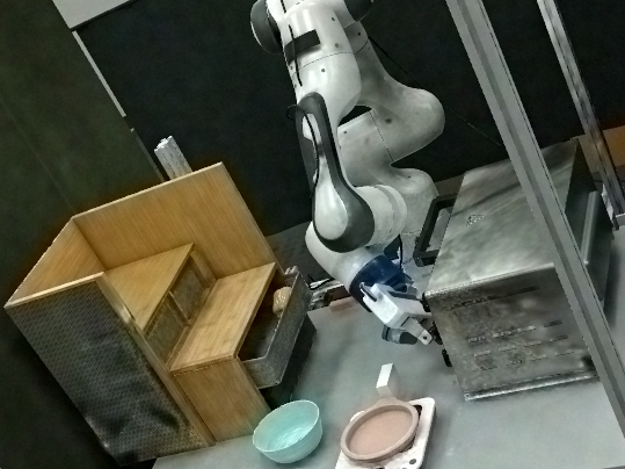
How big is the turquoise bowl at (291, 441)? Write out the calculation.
True size ≈ 11.8 cm
Edges: (257, 449), (319, 418)
Size in pixels = √((319 − 257)² + (449 − 418)²) = 69 px
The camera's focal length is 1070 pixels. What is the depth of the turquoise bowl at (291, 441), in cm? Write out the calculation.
Depth = focal length × true size ÷ size in pixels = 1070 × 11.8 ÷ 69 = 183.0 cm
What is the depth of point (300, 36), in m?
1.73
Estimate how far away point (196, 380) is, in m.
1.91
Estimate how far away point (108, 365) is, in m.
1.93
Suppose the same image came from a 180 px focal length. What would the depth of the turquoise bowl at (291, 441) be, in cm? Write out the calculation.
Depth = focal length × true size ÷ size in pixels = 180 × 11.8 ÷ 69 = 30.8 cm
